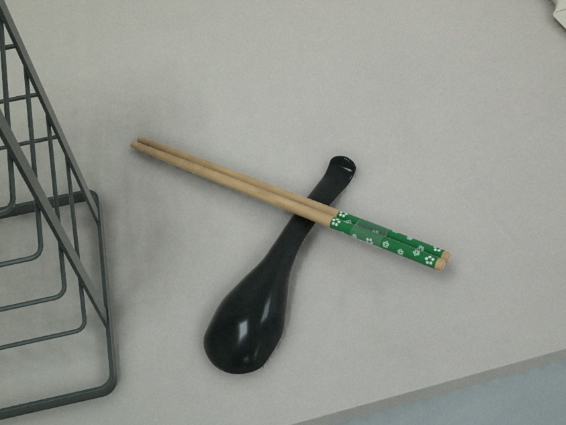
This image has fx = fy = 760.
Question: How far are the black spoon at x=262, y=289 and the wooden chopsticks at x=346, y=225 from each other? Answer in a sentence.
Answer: distance from the black spoon at x=262, y=289 to the wooden chopsticks at x=346, y=225 is roughly 61 millimetres

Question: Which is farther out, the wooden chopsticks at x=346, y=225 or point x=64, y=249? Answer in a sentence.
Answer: Checking the wooden chopsticks at x=346, y=225 against point x=64, y=249, the farther from the camera turns out to be the wooden chopsticks at x=346, y=225.

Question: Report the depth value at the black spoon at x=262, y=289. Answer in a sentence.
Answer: Seen from the camera, the black spoon at x=262, y=289 lies at a depth of 422 millimetres.

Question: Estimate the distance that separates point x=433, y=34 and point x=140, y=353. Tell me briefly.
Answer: The distance from point x=433, y=34 to point x=140, y=353 is 318 millimetres.

